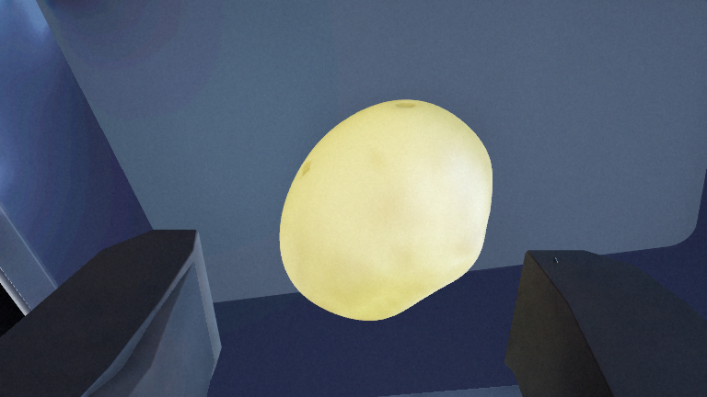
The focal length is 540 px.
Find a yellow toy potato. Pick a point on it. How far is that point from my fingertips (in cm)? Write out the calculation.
Where the fingertips would meet: pixel (367, 293), depth ≈ 8.4 cm
Yellow toy potato: pixel (348, 224), depth ≈ 8.8 cm
Ahead = object depth − fingertip depth = 8.8 − 8.4 = 0.4 cm
Right of the fingertips ≈ -0.3 cm
Down from the fingertips ≈ -1.1 cm
Total distance = √(ahead² + right² + down²) = √(0.4² + (-0.3)² + (-1.1)²) = 1.2 cm
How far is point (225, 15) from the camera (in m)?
0.10
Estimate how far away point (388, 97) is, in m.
0.11
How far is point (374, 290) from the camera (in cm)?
9.3
